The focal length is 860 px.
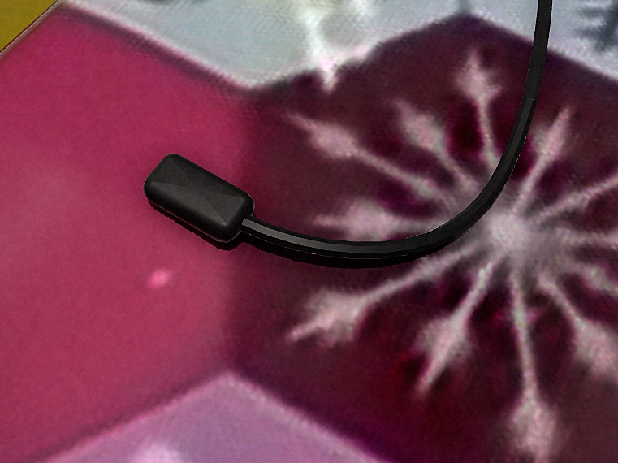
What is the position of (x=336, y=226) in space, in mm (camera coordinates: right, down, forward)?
(5, -1, 157)

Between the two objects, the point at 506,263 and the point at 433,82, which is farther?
the point at 433,82

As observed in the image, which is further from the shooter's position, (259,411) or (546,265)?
(546,265)

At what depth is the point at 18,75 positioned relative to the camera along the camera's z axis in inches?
6.55

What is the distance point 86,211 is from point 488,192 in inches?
2.94

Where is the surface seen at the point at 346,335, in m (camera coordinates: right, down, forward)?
(0.006, 0.018, 0.146)

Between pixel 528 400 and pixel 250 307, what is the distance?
4.9 cm

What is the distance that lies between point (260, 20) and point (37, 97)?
5.0 cm

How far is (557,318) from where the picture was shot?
0.15 m

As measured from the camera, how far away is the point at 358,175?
0.16 m

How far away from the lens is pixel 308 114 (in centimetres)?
17.0

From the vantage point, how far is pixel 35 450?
5.13 inches

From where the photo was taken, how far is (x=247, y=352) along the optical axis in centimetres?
14.3

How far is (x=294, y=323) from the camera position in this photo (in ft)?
0.48

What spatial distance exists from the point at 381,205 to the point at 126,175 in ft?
0.16

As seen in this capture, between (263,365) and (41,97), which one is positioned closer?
(263,365)

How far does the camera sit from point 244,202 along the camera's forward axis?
0.15 meters
